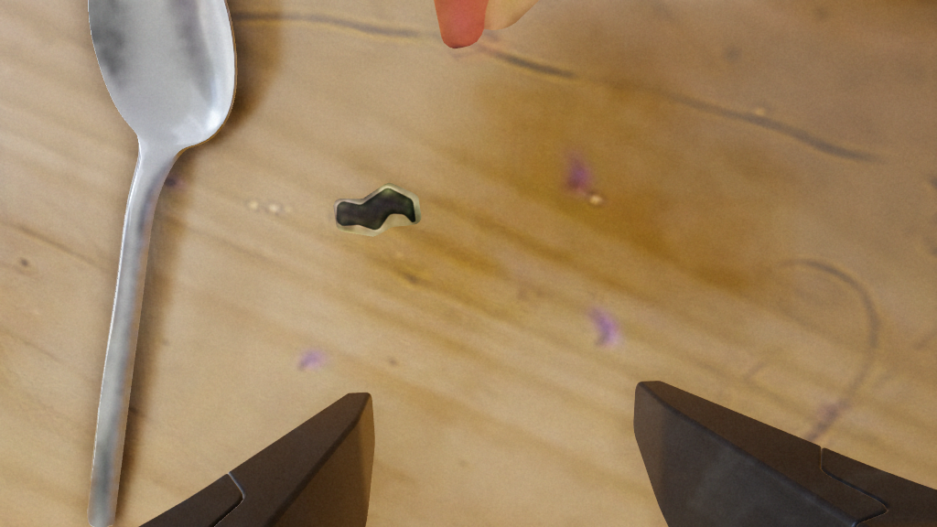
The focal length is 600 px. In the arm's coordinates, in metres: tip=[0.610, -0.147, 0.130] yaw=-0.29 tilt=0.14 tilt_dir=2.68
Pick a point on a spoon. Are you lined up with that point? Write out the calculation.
Spoon: pixel (184, 100)
Spot straight below the gripper: (511, 330)
Error right in the image ≈ -0.078 m
Error up in the image ≈ 0.058 m
Image right, in the arm's axes = (cos(yaw), sin(yaw)) = (cos(-0.29), sin(-0.29)) = (0.958, -0.286)
Image up, in the arm's axes = (-sin(yaw), cos(yaw)) = (0.286, 0.958)
Move = error right × image right + error up × image up = -0.078 × (0.958, -0.286) + 0.058 × (0.286, 0.958) = (-0.058, 0.078) m
Target = tip + move = (0.610, -0.147) + (-0.058, 0.078) = (0.552, -0.069) m
Length of the move = √((-0.058)² + 0.078²) = 0.097 m
Lined up (within 0.02 m)? 0.097 ≥ 0.02, so no
